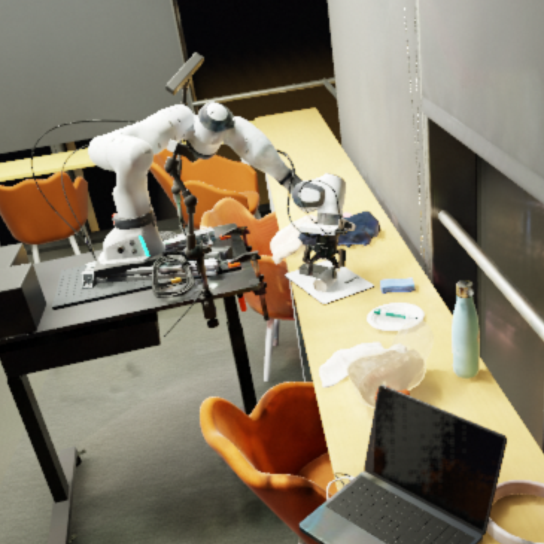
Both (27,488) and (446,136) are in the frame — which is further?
(27,488)

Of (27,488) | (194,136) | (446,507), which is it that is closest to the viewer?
(446,507)

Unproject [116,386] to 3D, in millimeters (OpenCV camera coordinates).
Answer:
(-782, 581, 3398)

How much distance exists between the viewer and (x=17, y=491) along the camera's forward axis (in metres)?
2.765

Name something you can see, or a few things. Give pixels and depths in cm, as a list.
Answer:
- laptop (389, 511): 135.6 cm

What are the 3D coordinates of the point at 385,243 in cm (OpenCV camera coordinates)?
(43.8, -10.6, 264.2)

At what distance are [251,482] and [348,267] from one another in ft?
3.860

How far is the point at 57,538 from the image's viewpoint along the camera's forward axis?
236.6cm

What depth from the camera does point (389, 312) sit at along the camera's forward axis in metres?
2.090

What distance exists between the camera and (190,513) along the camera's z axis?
8.194 feet

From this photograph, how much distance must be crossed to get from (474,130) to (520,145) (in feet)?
0.988

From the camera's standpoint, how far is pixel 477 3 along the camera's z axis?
162.2cm

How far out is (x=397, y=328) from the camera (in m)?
2.017

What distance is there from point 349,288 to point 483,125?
795 millimetres

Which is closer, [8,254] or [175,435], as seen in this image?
[8,254]

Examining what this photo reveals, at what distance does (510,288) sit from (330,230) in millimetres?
635

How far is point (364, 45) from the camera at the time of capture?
3120 mm

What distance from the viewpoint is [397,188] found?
2872 mm
